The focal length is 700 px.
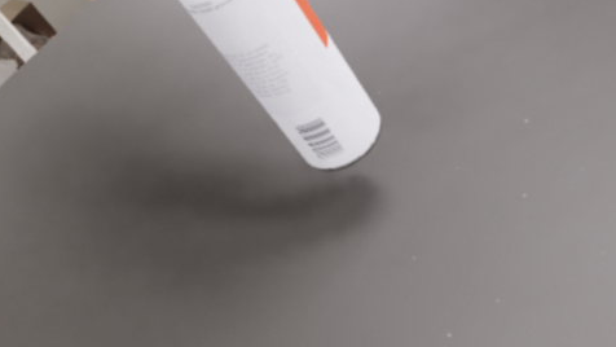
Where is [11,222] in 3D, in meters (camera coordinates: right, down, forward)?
(-0.278, 0.045, 0.647)

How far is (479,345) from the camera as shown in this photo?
1.162 ft

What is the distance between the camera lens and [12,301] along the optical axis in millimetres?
562

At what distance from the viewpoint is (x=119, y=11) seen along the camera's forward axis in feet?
2.859

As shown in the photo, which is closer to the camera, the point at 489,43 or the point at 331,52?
the point at 331,52

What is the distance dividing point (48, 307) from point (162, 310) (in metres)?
0.118

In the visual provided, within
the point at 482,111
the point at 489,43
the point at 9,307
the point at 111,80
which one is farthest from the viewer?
the point at 111,80

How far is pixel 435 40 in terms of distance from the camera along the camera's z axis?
1.751 ft

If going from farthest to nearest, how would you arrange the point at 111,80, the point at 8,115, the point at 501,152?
the point at 8,115, the point at 111,80, the point at 501,152

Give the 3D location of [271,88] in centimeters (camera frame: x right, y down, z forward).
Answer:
(-1.9, -4.4, 36.4)

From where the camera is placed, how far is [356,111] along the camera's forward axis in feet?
1.281

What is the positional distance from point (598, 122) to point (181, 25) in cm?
48.0

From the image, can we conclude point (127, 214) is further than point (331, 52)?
Yes

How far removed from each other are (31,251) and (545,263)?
42.7 centimetres

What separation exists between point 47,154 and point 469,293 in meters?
0.486

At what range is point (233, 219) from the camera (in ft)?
1.651

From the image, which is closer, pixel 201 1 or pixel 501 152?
pixel 201 1

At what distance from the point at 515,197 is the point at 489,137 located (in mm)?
53

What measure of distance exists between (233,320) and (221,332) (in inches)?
0.40

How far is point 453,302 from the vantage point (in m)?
0.377

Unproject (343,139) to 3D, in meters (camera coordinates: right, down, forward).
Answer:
(0.020, -0.019, 0.393)

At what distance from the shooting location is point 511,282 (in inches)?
14.53

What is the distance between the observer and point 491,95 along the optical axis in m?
0.468
